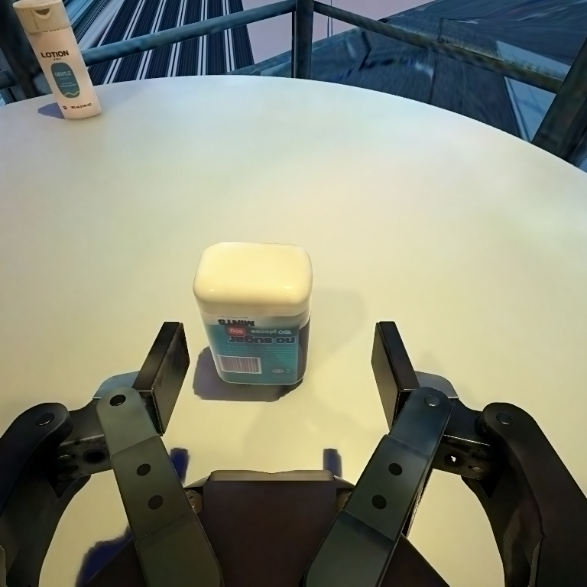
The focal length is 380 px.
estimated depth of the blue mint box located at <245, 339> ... 203 mm
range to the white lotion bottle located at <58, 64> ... 426 mm
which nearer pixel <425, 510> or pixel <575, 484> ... Pixel <575, 484>
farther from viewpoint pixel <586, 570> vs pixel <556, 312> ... Pixel <556, 312>
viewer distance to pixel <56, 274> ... 309 mm
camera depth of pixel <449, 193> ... 387 mm
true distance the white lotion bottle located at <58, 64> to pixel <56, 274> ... 277 mm
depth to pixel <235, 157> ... 424 mm
